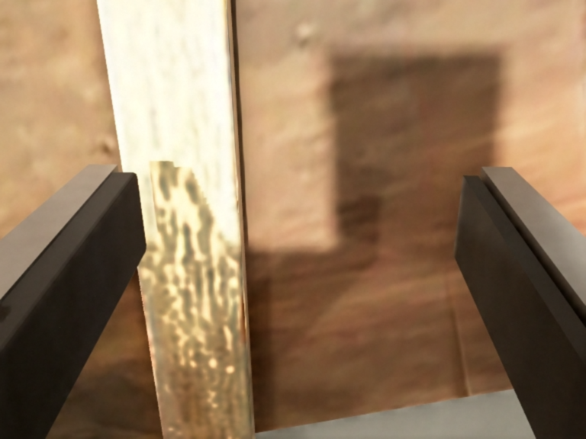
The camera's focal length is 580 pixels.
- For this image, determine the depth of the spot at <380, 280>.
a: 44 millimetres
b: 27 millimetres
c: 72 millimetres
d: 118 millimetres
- d
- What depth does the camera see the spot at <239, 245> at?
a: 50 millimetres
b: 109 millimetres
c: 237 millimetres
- b
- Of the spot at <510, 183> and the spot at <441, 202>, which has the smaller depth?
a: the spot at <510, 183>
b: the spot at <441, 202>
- a
